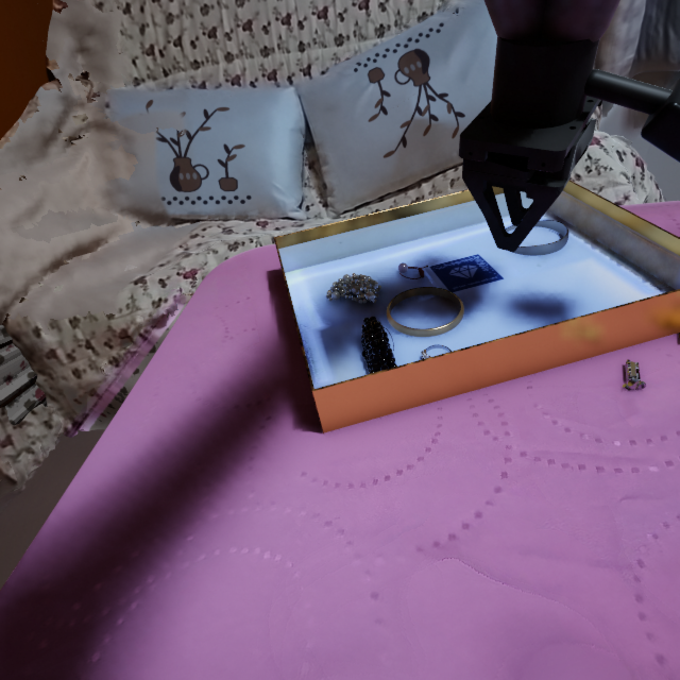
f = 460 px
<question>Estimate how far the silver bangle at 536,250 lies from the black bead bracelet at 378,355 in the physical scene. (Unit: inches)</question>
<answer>~8.3 in</answer>
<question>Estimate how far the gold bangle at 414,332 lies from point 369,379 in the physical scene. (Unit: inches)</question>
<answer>~3.7 in</answer>
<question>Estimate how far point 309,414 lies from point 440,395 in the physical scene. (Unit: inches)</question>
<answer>~3.7 in</answer>
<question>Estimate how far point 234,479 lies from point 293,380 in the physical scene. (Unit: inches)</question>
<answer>~3.6 in</answer>
